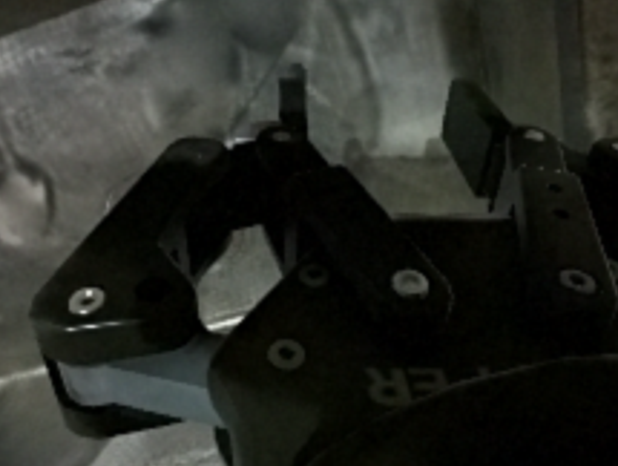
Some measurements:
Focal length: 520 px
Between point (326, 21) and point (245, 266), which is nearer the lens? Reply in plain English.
For point (245, 266) versus point (326, 21), closer to the camera is point (326, 21).
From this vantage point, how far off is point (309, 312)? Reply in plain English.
Point (309, 312) lies at roughly 83 mm from the camera.
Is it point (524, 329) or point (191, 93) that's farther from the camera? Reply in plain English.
Between point (524, 329) and point (191, 93), the more distant from the lens is point (191, 93).
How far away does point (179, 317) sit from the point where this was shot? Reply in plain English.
Point (179, 317) appears at a camera distance of 79 mm.
